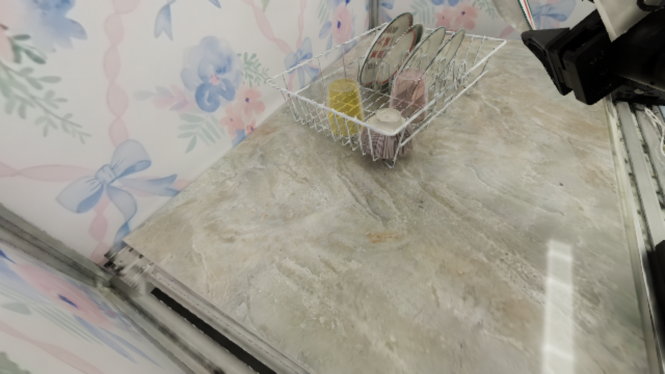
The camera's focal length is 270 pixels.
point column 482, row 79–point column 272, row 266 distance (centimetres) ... 72.2
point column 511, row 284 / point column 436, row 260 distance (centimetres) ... 9.4
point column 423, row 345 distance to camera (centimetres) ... 31.3
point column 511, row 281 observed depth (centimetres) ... 35.3
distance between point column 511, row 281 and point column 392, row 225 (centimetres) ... 17.2
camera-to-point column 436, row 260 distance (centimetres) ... 38.4
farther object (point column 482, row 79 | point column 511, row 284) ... point column 482, row 79
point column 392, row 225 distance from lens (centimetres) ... 43.1
